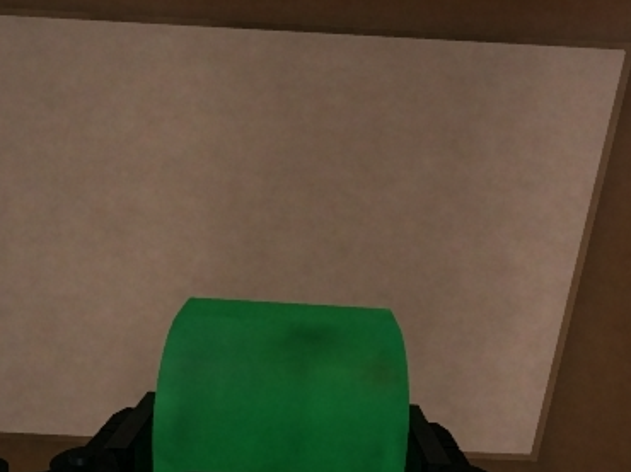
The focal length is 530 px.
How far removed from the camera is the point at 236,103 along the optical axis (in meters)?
0.174

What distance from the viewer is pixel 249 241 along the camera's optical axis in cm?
18.4

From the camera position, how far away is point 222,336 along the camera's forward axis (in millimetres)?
134

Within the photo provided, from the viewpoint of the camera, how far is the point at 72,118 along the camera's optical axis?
174 mm

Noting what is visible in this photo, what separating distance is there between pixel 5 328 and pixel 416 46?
0.173m

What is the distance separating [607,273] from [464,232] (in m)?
0.049

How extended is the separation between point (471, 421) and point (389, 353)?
0.303 feet

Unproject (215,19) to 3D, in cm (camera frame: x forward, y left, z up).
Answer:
(17.0, 3.1, 6.5)

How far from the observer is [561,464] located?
19.3cm

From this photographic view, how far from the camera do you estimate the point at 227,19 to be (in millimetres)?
169

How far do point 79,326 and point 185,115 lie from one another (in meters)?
0.086

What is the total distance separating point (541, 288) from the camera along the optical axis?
190 mm

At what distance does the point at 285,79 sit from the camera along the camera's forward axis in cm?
17.3

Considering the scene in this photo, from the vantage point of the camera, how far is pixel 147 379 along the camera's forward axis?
19.6 centimetres

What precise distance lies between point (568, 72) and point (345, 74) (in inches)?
2.75

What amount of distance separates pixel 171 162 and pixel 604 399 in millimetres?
165

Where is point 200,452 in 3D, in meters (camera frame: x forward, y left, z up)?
(0.123, 0.028, -0.053)

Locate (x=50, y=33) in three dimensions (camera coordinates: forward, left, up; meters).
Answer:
(0.169, 0.081, 0.061)
